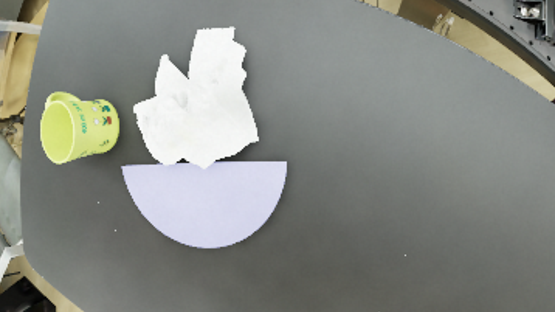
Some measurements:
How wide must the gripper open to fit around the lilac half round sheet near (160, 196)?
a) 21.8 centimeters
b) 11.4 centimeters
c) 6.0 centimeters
b
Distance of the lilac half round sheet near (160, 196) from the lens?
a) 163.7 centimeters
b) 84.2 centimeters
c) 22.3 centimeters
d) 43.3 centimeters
d
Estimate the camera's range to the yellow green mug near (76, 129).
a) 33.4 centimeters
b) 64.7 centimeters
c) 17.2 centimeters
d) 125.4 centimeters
a
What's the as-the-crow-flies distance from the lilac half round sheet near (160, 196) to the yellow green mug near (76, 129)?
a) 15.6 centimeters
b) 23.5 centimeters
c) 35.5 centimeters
a
